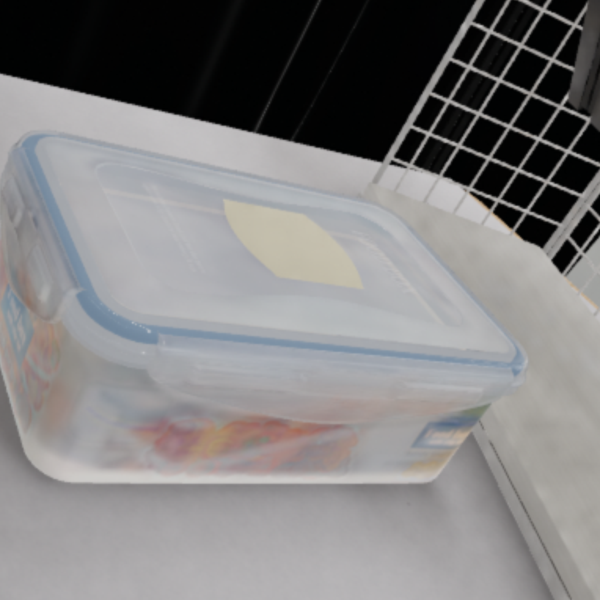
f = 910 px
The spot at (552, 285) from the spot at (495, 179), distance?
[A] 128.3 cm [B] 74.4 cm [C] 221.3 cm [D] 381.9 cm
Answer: A
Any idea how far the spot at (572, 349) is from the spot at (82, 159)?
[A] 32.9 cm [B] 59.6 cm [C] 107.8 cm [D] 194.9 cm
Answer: A
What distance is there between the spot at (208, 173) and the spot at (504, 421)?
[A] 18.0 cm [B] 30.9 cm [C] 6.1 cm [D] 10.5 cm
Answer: A
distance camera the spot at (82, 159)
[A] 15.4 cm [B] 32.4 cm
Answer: B
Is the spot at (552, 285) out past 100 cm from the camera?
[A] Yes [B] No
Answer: B
